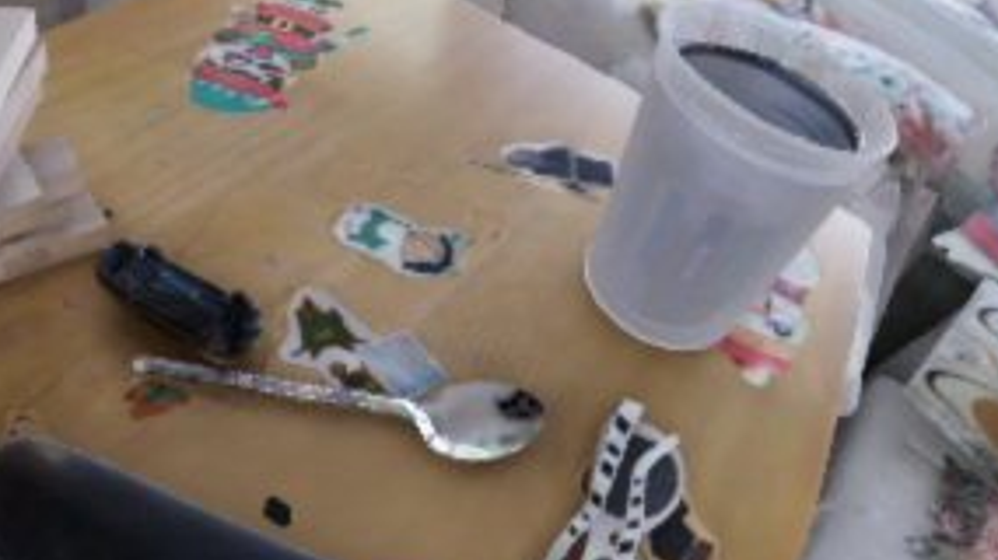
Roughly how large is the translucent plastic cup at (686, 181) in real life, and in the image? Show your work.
Real size ~ 16.6 cm
Edge pixels: (589, 289), (813, 42)
Size in pixels = sqrt((813 - 589)**2 + (289 - 42)**2) = 333 px
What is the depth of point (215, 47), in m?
0.459
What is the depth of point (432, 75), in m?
0.498
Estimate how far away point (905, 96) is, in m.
1.289
